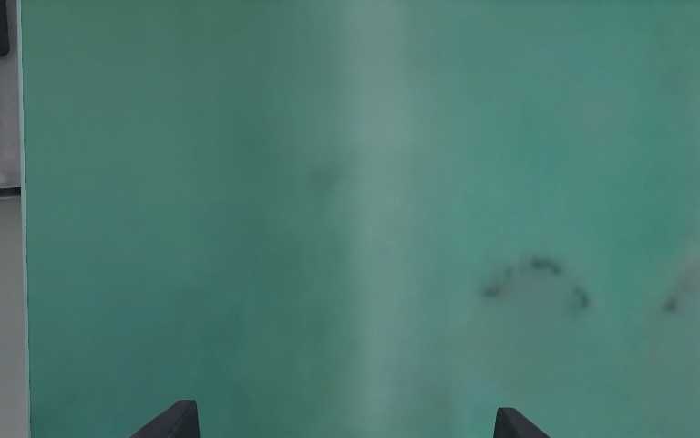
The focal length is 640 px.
> what is distance of pixel [270, 294] to the camera
Use millimeters.
262 millimeters
> Tell me if pixel [648, 339] is beyond 570 millimeters from the camera. Yes or no?
no
> What is the depth value of pixel [375, 229]? Use millimeters.
262 millimeters
> How far from the camera would you say pixel [465, 26] is? Use millimeters.
263 millimeters
> Pixel [435, 265] to pixel [648, 339], how far? Use millimeters.
93 millimeters
> What's the camera depth reading for pixel [578, 195]? Use millimeters.
263 millimeters
> Please estimate how far pixel [283, 394] lies from pixel [465, 26]. Use millimeters.
168 millimeters
> Does pixel [435, 265] sit beyond the 600 millimeters mark from the camera? Yes or no?
no
